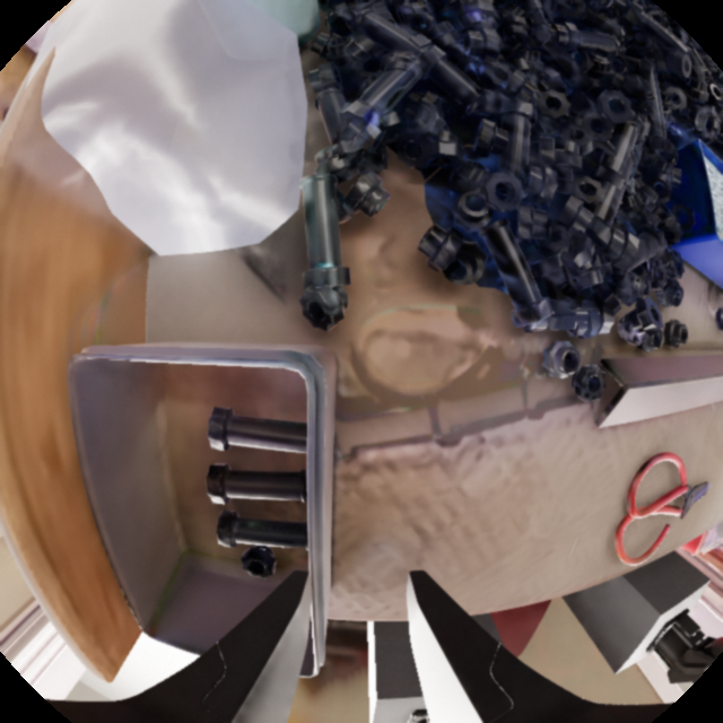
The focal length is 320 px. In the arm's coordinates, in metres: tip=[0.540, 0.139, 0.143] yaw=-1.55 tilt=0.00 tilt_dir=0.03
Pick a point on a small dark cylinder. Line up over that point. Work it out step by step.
Small dark cylinder: pixel (672, 330)
Going straight down, the gripper lands at: (360, 473)
Offset right in the picture ≈ 0.194 m
Offset up in the picture ≈ 0.075 m
Picture right, in the arm's axes = (cos(yaw), sin(yaw)) = (cos(-1.55), sin(-1.55)) = (0.021, -1.000)
Picture up, in the arm's axes = (-sin(yaw), cos(yaw)) = (1.000, 0.021)
Move = offset right × picture right + offset up × picture up = 0.194 × (0.021, -1.000) + 0.075 × (1.000, 0.021) = (0.079, -0.192) m
New position = tip + move = (0.540, 0.139) + (0.079, -0.192) = (0.619, -0.053) m
Distance to move = √(0.079² + (-0.192)²) = 0.208 m
Already lined up (within 0.02 m)? 0.208 ≥ 0.02, so no
